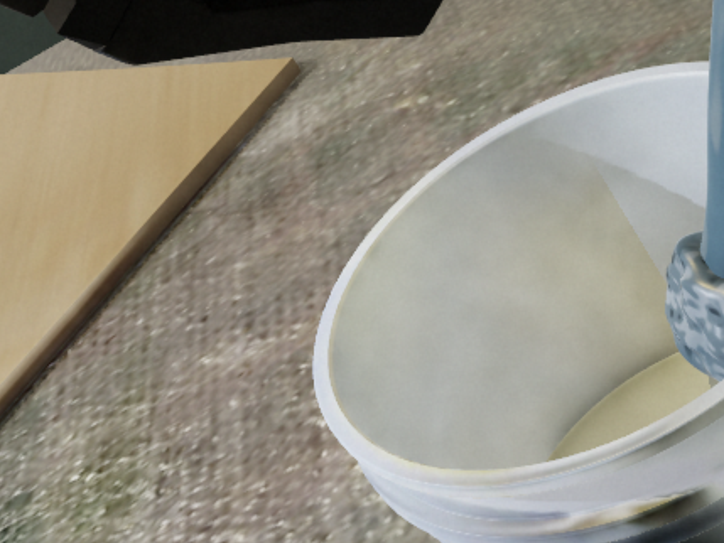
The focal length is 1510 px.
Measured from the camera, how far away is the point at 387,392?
1.468 ft

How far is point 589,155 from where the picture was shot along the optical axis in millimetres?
468

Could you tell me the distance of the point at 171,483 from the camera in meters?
0.753

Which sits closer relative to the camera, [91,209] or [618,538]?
[618,538]

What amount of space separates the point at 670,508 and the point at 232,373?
1.555 ft

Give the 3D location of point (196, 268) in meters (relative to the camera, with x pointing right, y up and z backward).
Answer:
(-0.098, 0.002, -0.902)

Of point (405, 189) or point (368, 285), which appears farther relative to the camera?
point (405, 189)

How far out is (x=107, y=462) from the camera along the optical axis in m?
0.797

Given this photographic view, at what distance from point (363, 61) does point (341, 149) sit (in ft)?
0.325

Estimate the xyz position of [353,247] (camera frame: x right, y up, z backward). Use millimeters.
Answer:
(-5, 13, -827)

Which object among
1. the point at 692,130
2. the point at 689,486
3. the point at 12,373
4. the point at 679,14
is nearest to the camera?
the point at 689,486

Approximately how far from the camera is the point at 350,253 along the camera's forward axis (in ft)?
2.703

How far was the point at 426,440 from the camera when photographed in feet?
1.509

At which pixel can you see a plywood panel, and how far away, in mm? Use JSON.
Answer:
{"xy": [112, 154], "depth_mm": 1058}

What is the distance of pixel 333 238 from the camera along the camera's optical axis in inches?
33.27

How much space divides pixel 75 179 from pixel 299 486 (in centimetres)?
43.1

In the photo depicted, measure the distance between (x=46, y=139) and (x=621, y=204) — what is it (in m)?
0.740

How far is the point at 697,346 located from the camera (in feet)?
1.372
